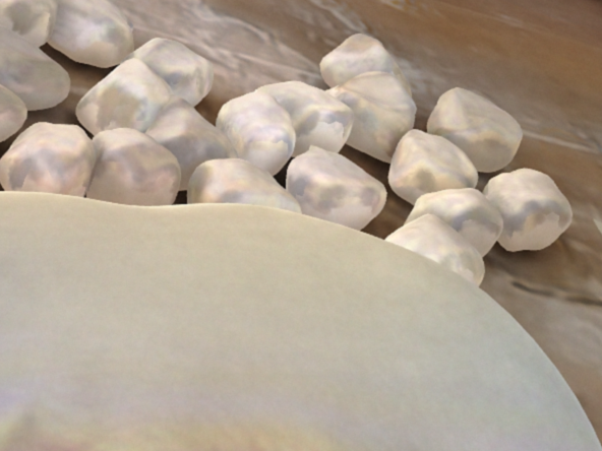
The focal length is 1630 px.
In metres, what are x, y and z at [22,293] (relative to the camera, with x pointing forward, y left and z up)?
(0.274, 0.047, -0.011)

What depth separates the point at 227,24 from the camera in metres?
0.53

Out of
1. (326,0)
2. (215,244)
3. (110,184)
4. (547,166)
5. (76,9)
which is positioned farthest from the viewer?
(326,0)

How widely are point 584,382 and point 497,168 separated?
0.09 m

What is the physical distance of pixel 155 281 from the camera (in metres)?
0.28

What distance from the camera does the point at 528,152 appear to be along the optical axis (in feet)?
1.74

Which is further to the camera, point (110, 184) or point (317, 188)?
point (317, 188)

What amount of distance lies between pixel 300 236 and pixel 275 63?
0.21 metres

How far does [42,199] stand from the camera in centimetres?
30.7

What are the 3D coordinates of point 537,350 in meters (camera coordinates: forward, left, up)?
(0.328, -0.048, -0.025)

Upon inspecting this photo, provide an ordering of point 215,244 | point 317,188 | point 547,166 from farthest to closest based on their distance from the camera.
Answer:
1. point 547,166
2. point 317,188
3. point 215,244

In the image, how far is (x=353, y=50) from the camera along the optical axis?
506 millimetres

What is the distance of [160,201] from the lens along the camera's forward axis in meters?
0.41

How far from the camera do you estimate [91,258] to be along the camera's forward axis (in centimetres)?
28.6

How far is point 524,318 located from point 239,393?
0.627ft

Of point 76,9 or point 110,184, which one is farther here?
point 76,9

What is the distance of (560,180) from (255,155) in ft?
0.40

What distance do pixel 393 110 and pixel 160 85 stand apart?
3.19 inches

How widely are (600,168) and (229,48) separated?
0.426 ft

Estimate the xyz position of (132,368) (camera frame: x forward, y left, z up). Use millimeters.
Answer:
(268, 28, -23)

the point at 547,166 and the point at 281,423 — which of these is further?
the point at 547,166

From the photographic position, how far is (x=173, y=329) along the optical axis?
27.6 cm

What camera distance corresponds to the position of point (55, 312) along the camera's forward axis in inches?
10.71
